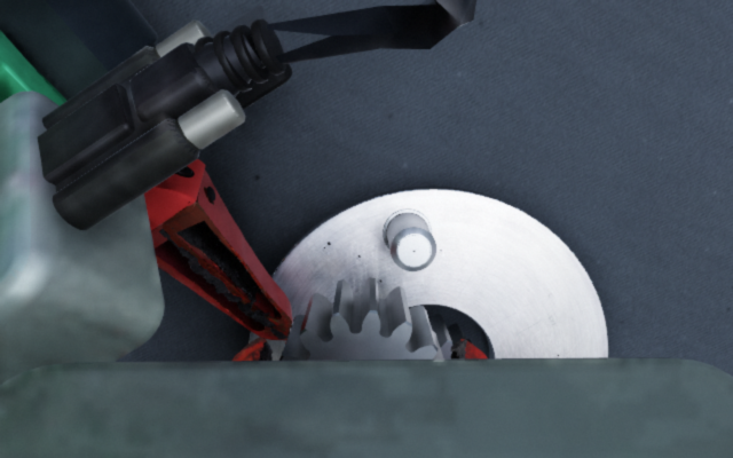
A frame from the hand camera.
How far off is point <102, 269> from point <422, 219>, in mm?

124

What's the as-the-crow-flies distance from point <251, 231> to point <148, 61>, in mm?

120

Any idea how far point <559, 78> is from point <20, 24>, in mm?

158

